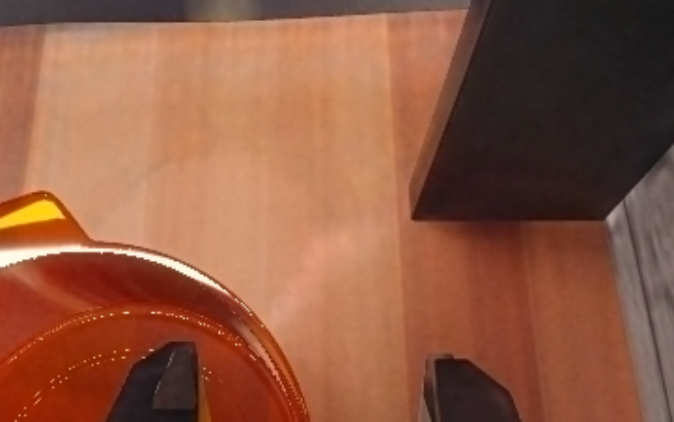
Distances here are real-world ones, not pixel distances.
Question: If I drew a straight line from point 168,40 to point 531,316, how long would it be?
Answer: About 11.3 centimeters apart.

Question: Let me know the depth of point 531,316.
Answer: Estimated at 16.4 centimeters.

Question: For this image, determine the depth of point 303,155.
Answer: It's roughly 17.8 centimeters from the lens.

